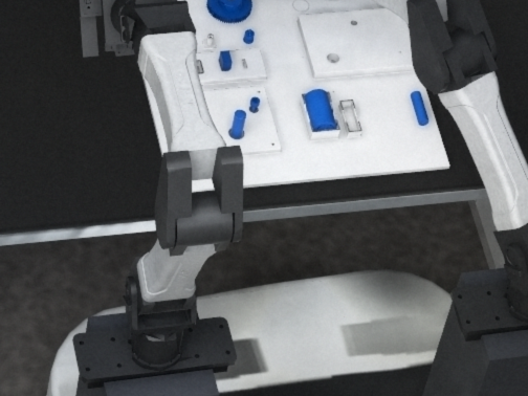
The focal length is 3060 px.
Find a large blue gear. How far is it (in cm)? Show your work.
Pixel: (224, 11)
Opposite edges: (207, 1), (252, 6)
Span in pixels = √((252 - 207)² + (6 - 1)²) = 45 px
Actual span ≈ 6.2 cm
Depth = focal length · actual span / span in pixels = 3060 · 6.2 / 45 = 421.6 cm
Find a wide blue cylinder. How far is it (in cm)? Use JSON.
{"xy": [314, 107], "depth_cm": 410.6}
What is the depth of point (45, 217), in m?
3.963
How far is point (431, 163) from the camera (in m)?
4.119
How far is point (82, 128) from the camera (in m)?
4.064
